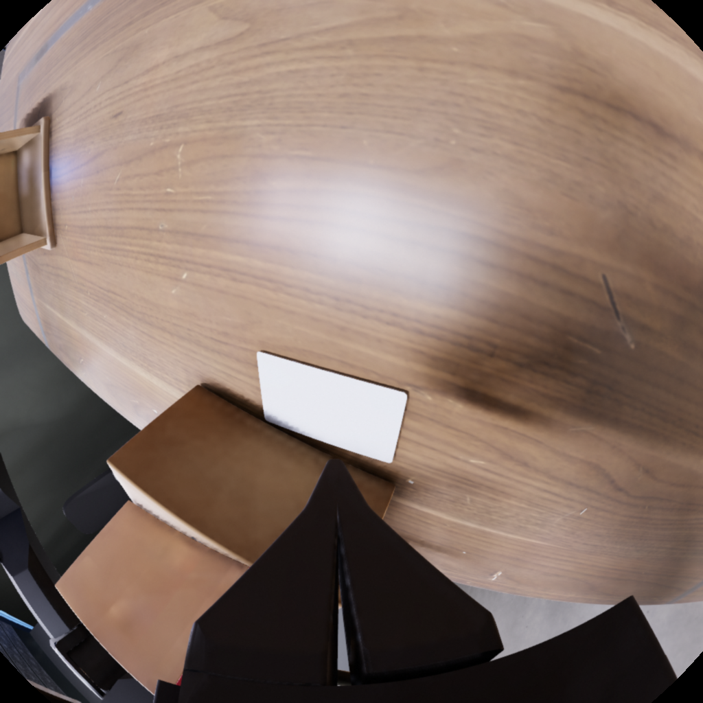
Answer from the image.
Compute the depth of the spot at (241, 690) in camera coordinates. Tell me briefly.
About 21 mm.
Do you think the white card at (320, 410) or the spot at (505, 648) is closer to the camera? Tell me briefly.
The white card at (320, 410), by the look of it.
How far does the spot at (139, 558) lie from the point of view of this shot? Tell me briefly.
Its depth is about 128 mm.
